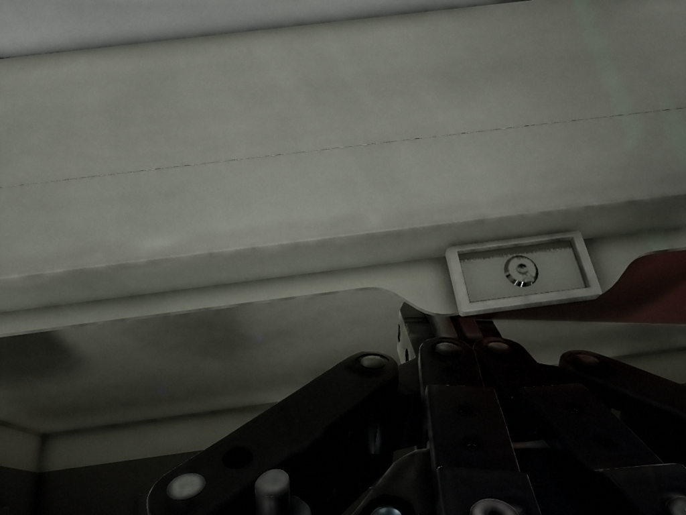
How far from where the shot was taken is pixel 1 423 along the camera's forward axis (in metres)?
0.31

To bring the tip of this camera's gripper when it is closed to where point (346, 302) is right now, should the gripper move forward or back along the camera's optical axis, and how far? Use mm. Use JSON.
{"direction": "forward", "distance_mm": 45}

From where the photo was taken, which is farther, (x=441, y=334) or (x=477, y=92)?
(x=441, y=334)

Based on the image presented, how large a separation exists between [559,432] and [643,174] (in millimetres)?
44

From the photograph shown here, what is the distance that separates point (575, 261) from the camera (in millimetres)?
91

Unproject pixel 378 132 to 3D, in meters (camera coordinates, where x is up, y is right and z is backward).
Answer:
(0.021, 0.006, -0.093)

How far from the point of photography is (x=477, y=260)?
0.09 m

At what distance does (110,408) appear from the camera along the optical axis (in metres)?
0.32

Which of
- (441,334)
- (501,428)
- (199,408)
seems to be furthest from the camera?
(199,408)

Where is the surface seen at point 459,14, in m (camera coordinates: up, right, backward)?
(0.046, 0.022, -0.104)

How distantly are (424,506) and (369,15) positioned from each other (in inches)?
3.42

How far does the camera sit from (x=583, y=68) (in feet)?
0.32

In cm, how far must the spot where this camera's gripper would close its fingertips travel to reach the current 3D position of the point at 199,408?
22.2

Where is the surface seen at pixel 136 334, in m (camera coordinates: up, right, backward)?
(-0.031, -0.082, -0.218)

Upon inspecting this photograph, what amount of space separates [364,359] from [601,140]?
0.06 m

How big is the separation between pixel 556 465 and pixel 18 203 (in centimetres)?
9.8

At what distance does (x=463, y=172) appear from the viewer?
0.09m

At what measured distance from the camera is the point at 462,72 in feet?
0.32

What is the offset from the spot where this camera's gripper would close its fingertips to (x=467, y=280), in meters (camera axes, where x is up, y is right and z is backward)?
(0.015, -0.007, 0.081)

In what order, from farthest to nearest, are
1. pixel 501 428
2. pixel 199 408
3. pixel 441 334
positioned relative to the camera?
pixel 199 408 > pixel 441 334 > pixel 501 428

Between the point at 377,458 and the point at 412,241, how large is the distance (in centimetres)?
5.4

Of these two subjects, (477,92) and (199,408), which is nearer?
(477,92)

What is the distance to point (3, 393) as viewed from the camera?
10.39 inches

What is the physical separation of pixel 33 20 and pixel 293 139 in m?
0.05

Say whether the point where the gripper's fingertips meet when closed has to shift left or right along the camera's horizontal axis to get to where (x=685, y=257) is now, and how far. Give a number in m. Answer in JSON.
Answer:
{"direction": "right", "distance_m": 0.048}

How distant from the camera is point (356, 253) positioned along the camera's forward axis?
0.09 m
